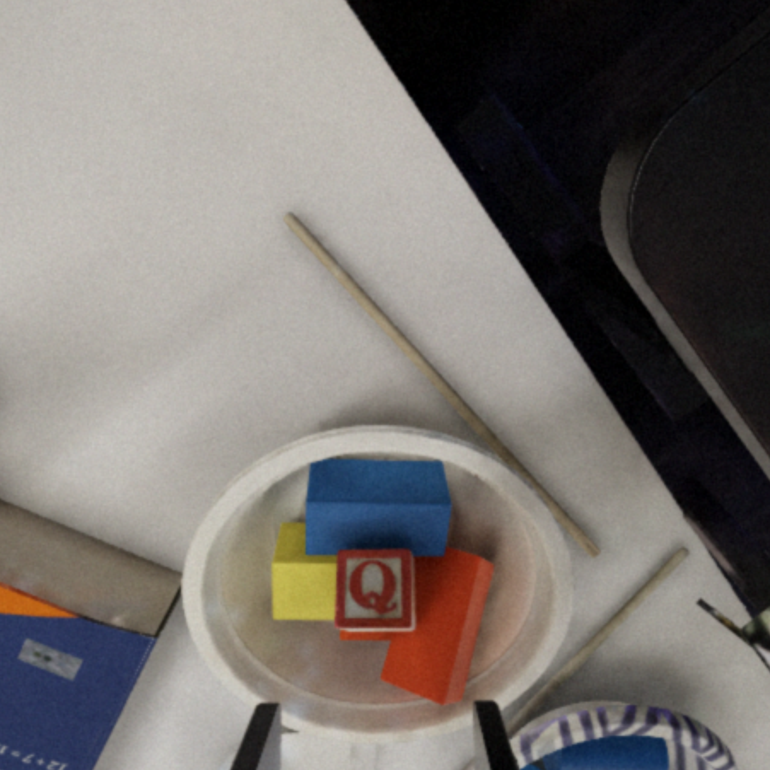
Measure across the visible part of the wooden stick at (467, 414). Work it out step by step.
Physical span ≈ 21.7 cm
Opposite edges: (286, 215), (597, 556)
Apparent span = √((597 - 286)² + (556 - 215)²) = 462 px
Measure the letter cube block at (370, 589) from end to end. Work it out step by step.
Physical span ≈ 3.1 cm
Opposite edges: (336, 589), (414, 589)
Apparent span = 414 - 336 = 78 px
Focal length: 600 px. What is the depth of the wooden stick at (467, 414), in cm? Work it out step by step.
Distance = focal length · physical span / apparent span = 600 · 21.7 / 462 = 28.2 cm
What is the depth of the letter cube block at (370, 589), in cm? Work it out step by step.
Distance = focal length · physical span / apparent span = 600 · 3.1 / 78 = 23.8 cm
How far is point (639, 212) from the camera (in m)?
0.106
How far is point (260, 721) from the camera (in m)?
0.148
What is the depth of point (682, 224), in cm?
10.7
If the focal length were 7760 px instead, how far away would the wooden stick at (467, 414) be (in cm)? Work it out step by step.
Distance = focal length · physical span / apparent span = 7760 · 21.7 / 462 = 364.5 cm
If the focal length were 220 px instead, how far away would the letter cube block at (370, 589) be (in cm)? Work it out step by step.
Distance = focal length · physical span / apparent span = 220 · 3.1 / 78 = 8.7 cm
